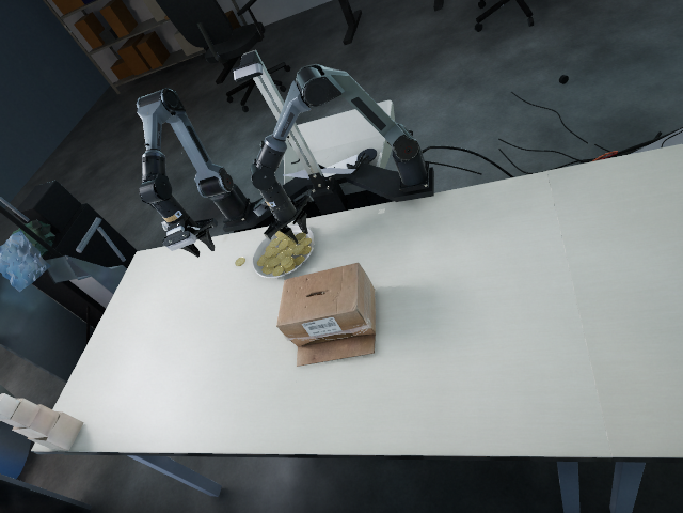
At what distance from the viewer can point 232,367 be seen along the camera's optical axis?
113.7 cm

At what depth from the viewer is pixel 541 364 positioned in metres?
0.856

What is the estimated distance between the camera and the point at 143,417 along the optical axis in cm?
113.9

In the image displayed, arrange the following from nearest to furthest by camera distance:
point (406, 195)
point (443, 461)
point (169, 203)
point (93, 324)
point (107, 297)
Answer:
point (169, 203) → point (406, 195) → point (443, 461) → point (107, 297) → point (93, 324)

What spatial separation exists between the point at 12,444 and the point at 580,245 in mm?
2556

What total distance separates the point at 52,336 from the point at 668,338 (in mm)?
2721

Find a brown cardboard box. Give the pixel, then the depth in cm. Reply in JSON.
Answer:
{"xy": [331, 298], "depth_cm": 101.5}

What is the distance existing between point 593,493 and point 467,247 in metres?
0.851

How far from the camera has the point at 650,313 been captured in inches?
33.05

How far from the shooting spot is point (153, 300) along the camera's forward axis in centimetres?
143.0

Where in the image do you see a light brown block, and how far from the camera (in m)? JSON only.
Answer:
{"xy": [72, 424], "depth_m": 1.173}

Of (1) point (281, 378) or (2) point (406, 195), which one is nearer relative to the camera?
(1) point (281, 378)

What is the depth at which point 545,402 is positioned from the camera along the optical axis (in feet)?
2.660

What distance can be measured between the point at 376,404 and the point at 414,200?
590 mm

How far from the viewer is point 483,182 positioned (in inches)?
90.45

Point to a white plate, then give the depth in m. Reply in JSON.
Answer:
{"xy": [263, 244], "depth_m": 1.385}

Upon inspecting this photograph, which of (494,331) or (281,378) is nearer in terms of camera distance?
(494,331)

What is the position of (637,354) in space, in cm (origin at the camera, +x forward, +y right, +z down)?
(80.3, 52.1, 17.2)

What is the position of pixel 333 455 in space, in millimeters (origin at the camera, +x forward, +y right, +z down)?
(902, -16, 393)

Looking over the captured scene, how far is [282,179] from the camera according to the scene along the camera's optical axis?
301.9 cm
